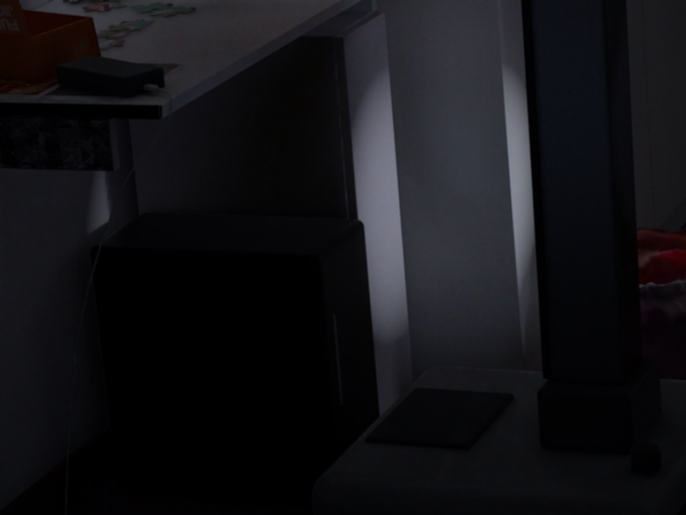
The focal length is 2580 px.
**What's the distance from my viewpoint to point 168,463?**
3.87 m.

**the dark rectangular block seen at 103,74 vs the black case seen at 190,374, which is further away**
The black case.

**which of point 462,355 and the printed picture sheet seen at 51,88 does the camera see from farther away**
Point 462,355.

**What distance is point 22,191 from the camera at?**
3.70 m.

